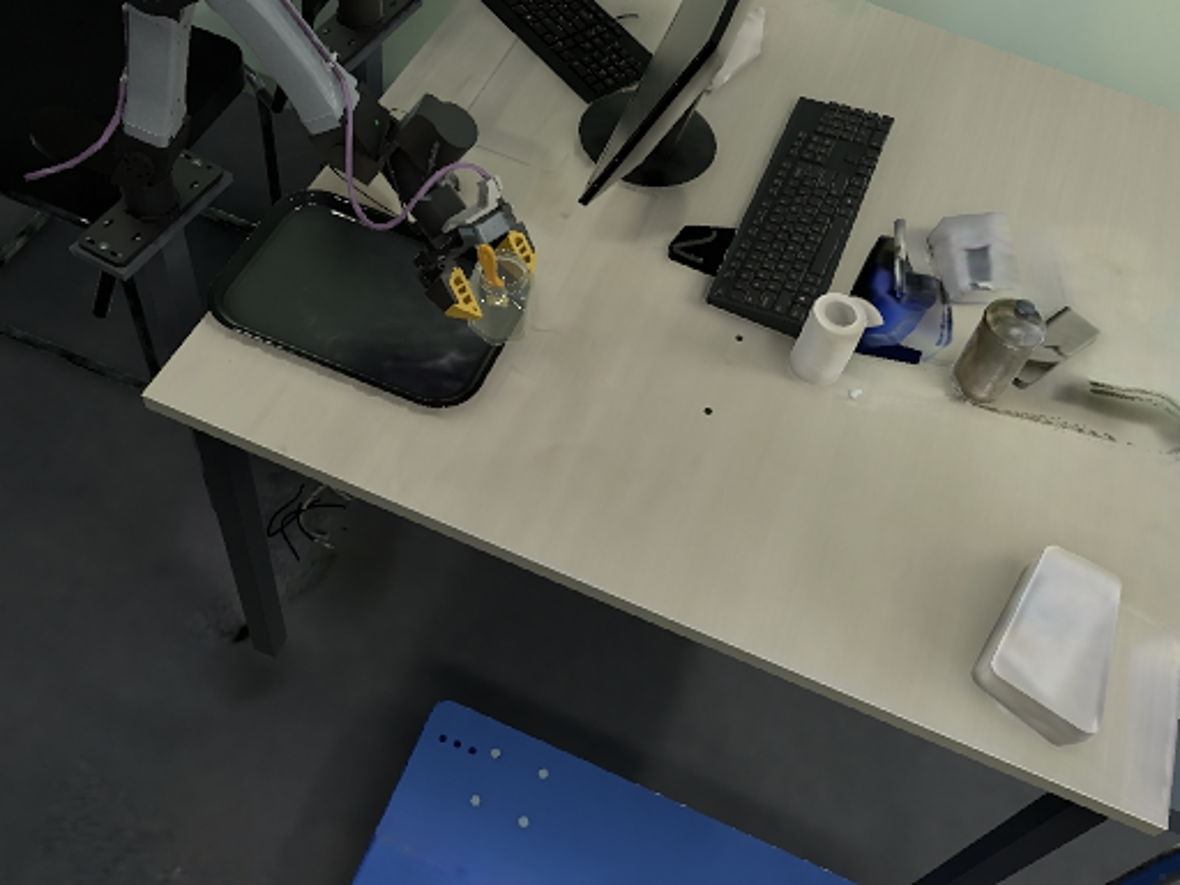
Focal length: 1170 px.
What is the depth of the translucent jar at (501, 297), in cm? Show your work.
Physical span ~ 10.8 cm
Edges: (501, 248), (501, 343)
Apparent span = 343 - 248 = 95 px
Depth = focal length * physical span / apparent span = 1170 * 10.8 / 95 = 133.0 cm
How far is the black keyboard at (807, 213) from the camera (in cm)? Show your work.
Physical span ~ 14.6 cm
Edges: (756, 190), (850, 233)
Apparent span = sqrt((850 - 756)**2 + (233 - 190)**2) = 103 px
Depth = focal length * physical span / apparent span = 1170 * 14.6 / 103 = 165.8 cm
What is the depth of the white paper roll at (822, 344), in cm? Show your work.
Physical span ~ 12.2 cm
Edges: (797, 375), (861, 297)
Apparent span = sqrt((861 - 797)**2 + (375 - 297)**2) = 101 px
Depth = focal length * physical span / apparent span = 1170 * 12.2 / 101 = 141.3 cm
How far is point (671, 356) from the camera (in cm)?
145.7
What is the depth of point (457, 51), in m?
1.726
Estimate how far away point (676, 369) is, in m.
1.446
